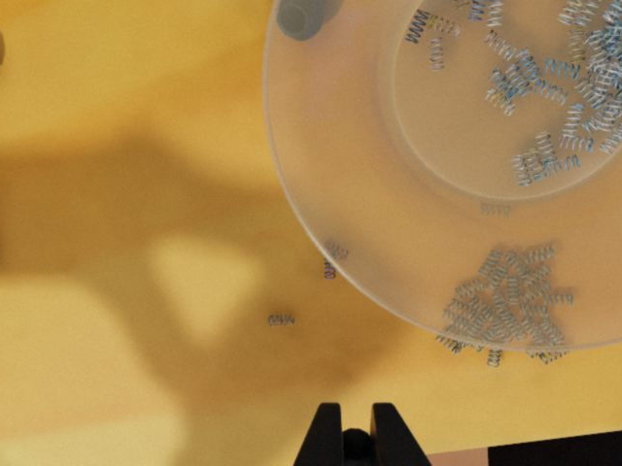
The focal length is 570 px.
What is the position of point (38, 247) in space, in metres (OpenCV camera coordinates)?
(-0.136, 0.007, 0.287)

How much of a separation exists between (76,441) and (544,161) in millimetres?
289

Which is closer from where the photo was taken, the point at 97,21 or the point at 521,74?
the point at 521,74

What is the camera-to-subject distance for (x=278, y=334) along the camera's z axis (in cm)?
26.8

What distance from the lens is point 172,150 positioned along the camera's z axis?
0.250 meters

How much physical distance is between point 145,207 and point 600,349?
0.206 metres

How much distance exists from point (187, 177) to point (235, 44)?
0.203 feet

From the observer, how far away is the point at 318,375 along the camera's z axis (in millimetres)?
270

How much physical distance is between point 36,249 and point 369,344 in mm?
172

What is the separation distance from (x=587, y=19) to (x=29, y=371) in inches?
12.44

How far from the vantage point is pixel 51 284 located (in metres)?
0.293

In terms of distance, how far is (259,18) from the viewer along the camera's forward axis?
222 mm

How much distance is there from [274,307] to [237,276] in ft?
0.073

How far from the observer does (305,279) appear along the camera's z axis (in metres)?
0.255

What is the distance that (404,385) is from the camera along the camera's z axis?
26.0 centimetres

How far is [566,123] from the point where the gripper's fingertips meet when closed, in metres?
0.139

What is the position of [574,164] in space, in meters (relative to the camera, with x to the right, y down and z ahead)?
(0.095, -0.025, 0.203)

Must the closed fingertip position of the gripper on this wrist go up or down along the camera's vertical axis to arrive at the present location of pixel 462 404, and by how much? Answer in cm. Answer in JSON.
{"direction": "down", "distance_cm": 3.9}

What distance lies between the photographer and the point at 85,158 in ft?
0.862

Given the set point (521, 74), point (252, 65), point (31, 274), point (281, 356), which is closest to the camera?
point (521, 74)

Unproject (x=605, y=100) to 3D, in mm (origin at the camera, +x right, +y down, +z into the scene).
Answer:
(100, -45, 192)

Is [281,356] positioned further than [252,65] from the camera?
Yes

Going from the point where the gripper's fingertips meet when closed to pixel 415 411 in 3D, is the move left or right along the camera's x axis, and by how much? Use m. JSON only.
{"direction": "right", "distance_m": 0.040}

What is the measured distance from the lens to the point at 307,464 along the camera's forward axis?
96mm

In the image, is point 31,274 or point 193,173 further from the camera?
point 31,274

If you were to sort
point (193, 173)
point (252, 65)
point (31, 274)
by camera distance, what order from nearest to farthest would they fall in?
1. point (252, 65)
2. point (193, 173)
3. point (31, 274)

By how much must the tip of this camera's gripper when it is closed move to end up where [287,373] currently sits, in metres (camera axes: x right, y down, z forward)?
(-0.020, 0.030, 0.159)
